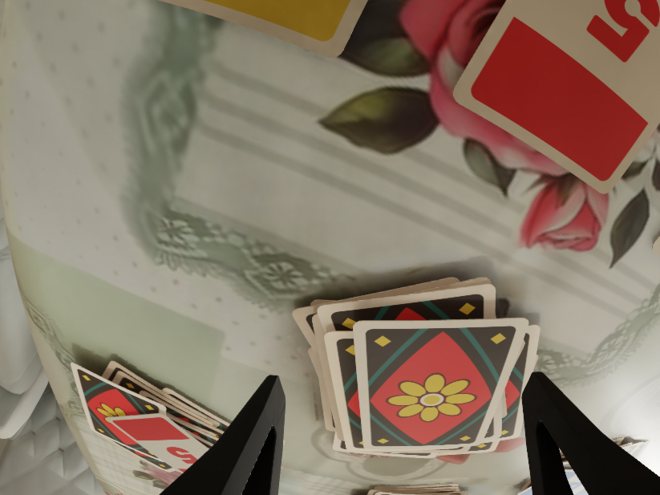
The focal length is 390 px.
Report the distance the spot at pixel (580, 348) lies ahead of the fingertips along the gripper's heading. Answer in centimeters. Tell me briefly.
Answer:
2.1 cm ahead.
left or right for the spot at pixel (580, 348)
Tell me briefly.
Answer:
Right!
